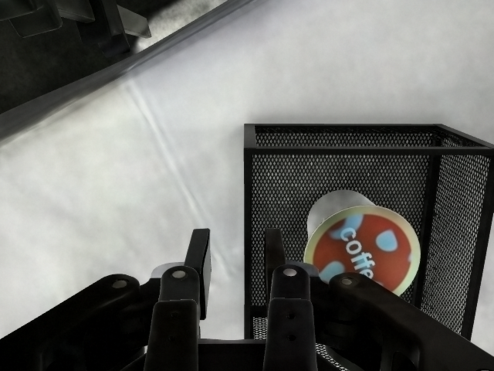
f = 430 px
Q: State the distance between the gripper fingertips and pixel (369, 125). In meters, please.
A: Around 0.089m to pixel (369, 125).
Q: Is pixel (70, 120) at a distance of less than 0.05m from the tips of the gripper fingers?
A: No
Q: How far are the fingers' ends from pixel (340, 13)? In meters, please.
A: Approximately 0.119m.
